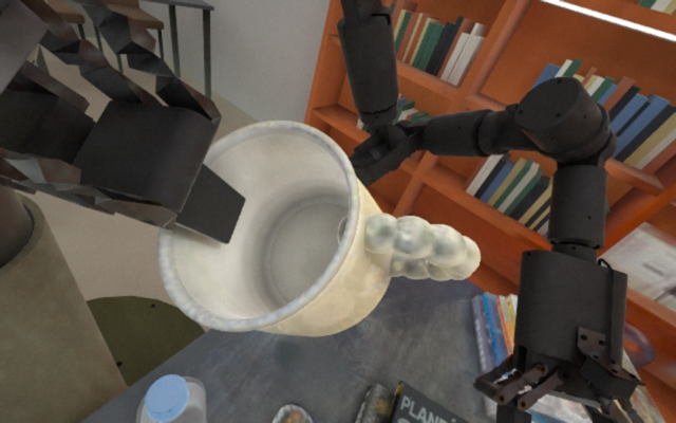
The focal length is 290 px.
(1) What's the distance from my viewpoint to the blue book seen at (502,354)? Answer in cm. Round it. Spell it out.
Solution: fifty-two centimetres
(2) How far is the cream mug seen at (296,260) from where the picture was taken? Answer in cm. Round it. Spell it out.
Solution: eighteen centimetres
(3) Which sits closer to the camera, point (475,385) or point (152,210), in this frame?
Solution: point (152,210)
(4) point (160,184) further from lens than point (581,388)
(Y/N)
Solution: N
(5) Estimate the distance between the camera and point (585,253). Answer in cm. Round it. Spell it out.
Solution: twenty-eight centimetres
(6) Need depth of point (544,275) from the camera. Answer in cm. Round it. Spell it out.
Solution: twenty-seven centimetres
(7) I'd like the distance from the camera to point (529,178). Answer in cm. Round it. Spell it out.
Solution: one hundred thirty-two centimetres
